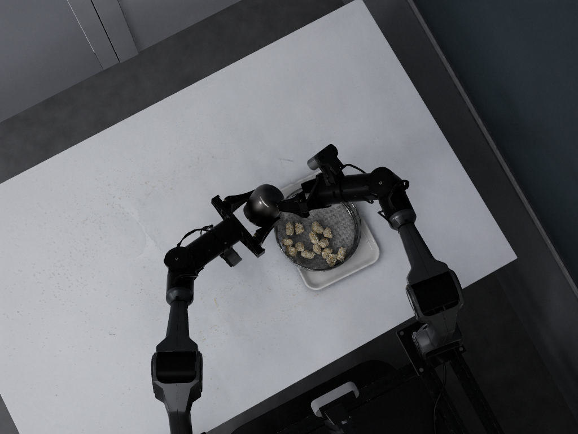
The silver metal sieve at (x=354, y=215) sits 2.3 m from the camera.
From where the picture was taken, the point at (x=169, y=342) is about 1.9 m away.
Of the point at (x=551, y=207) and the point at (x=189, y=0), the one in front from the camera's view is the point at (x=551, y=207).
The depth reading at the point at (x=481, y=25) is 2.2 m.
